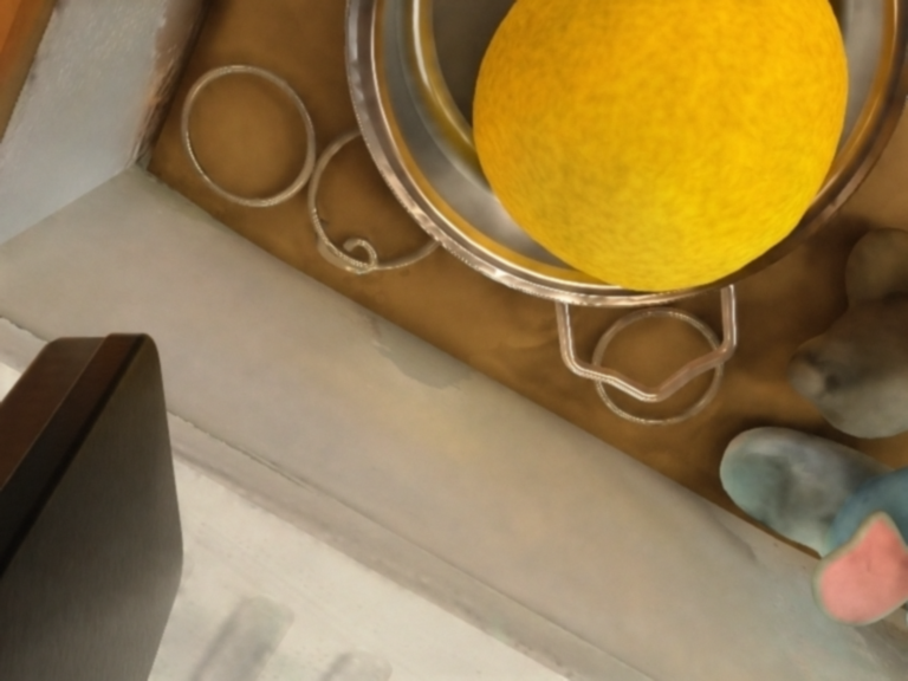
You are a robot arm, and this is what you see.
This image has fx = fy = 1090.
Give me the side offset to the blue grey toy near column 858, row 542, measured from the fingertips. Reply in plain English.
My estimate is 6.5 cm to the right.

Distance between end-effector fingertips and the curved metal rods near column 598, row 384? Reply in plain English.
Something like 16.8 cm.

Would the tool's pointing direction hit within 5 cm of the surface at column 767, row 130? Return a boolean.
True

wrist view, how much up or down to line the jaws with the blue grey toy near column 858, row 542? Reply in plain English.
Just 8.5 cm down.

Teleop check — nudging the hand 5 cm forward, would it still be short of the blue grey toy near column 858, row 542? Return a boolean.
True

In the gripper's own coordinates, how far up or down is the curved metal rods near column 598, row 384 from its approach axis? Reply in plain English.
It's 7.8 cm down.

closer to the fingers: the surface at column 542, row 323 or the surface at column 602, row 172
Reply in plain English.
Closer one's the surface at column 602, row 172.

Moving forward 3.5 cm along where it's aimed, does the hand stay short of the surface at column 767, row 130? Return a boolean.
True

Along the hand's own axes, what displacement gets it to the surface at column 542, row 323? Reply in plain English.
Move the gripper 0.7 cm to the right, 6.3 cm down and 15.2 cm forward.

